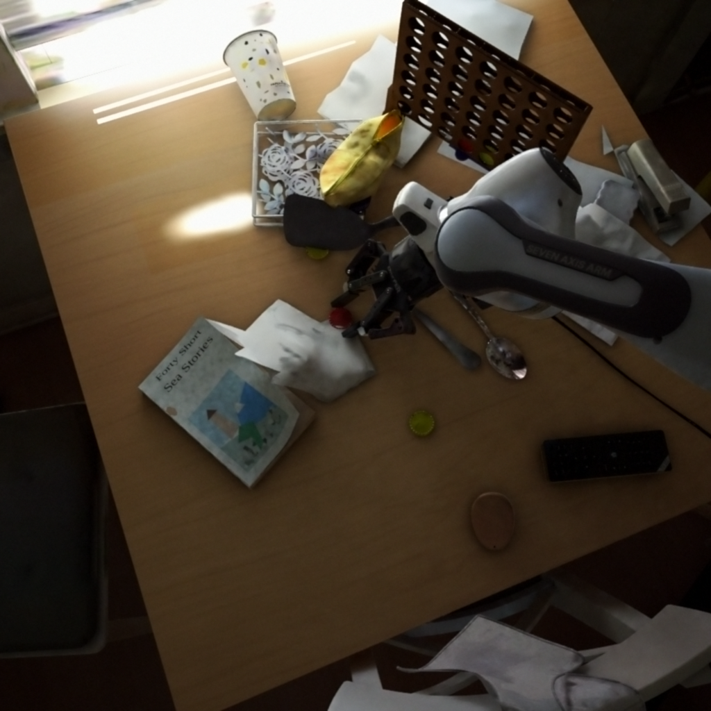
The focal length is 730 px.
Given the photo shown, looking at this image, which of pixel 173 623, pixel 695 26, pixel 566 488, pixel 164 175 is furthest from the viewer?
pixel 695 26

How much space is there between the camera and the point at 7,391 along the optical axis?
67.94 inches

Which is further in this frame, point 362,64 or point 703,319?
point 362,64

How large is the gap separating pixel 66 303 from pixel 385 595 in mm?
579

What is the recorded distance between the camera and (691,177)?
195.2cm

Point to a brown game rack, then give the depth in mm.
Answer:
(516, 116), 907 mm

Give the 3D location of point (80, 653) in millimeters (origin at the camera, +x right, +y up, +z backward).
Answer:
(-430, -466, -1147)

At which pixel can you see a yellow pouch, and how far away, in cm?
(360, 185), 98.4 cm

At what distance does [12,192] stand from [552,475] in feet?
3.510

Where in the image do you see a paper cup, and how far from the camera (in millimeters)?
[249, 55], 1051 millimeters

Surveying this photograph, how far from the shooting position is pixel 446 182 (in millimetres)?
1081

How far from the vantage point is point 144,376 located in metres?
0.979

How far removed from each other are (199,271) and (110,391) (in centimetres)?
20.5

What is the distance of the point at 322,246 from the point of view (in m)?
1.033

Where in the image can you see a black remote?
(610, 450)

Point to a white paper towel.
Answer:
(303, 355)

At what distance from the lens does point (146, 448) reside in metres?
0.949

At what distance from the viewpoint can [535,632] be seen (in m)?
1.591

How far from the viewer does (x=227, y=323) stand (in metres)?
1.004

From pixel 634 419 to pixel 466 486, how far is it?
0.806ft

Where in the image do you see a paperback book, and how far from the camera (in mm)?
(208,380), 948 mm

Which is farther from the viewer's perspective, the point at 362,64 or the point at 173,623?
the point at 362,64

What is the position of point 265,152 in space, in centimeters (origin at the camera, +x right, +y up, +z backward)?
(-13.4, 30.2, -108.9)
